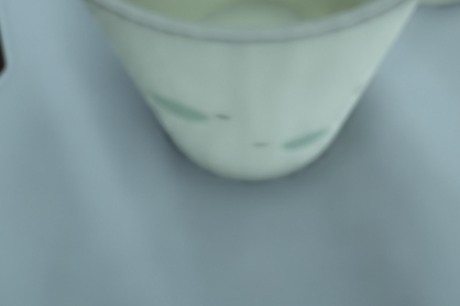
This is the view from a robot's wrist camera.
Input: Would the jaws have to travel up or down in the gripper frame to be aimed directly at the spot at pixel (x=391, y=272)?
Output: Down.
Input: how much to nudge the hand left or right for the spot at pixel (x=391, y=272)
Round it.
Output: Right 3 cm.
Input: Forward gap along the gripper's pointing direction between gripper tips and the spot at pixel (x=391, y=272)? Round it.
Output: ~3 cm.
